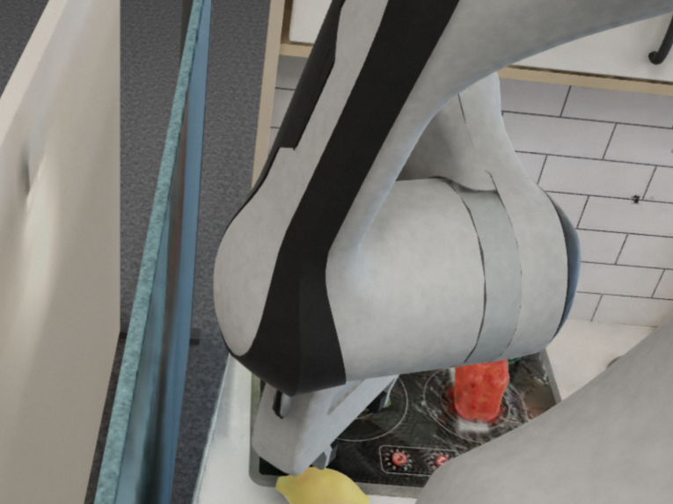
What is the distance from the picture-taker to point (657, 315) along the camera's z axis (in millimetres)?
947

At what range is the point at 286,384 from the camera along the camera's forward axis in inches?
16.85

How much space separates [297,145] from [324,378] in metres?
0.11

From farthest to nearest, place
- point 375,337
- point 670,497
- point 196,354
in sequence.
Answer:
point 196,354
point 375,337
point 670,497

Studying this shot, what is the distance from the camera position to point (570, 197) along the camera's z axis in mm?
854

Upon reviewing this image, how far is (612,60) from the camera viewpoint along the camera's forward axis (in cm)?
70.2

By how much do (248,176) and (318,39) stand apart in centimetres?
187.1

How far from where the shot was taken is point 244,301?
1.366ft

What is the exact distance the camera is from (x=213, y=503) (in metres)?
0.71

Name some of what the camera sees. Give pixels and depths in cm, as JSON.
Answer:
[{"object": "yellow produce", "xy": [324, 496], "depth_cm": 68.5}]

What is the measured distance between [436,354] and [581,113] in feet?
1.40

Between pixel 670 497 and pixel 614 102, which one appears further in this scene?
pixel 614 102

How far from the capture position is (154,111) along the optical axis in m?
2.41

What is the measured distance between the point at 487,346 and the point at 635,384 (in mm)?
191

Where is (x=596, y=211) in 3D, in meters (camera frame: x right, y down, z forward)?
(0.236, -0.037, 0.865)

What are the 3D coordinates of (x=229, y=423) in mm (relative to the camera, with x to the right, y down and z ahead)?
(-89, 143, 771)

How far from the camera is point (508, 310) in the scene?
441 mm

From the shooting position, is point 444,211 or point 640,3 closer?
point 640,3
